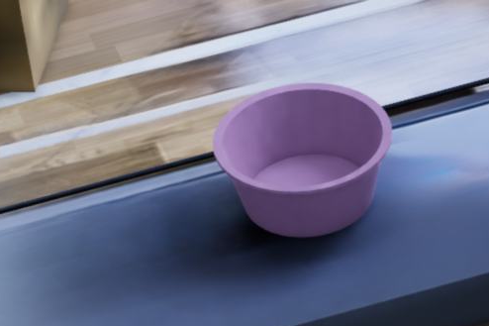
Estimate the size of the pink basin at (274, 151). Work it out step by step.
Physical span ~ 28.6 cm
Edges: (216, 160), (382, 160)
Apparent span = 382 - 216 = 166 px
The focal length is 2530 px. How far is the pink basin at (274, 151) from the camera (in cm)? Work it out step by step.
Distance from the camera = focal length * physical span / apparent span = 2530 * 28.6 / 166 = 435.9 cm
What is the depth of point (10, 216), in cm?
450.9
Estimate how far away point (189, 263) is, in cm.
434.6
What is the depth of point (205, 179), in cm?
452.8
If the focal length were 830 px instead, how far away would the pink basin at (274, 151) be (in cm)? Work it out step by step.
Distance from the camera = focal length * physical span / apparent span = 830 * 28.6 / 166 = 143.0 cm
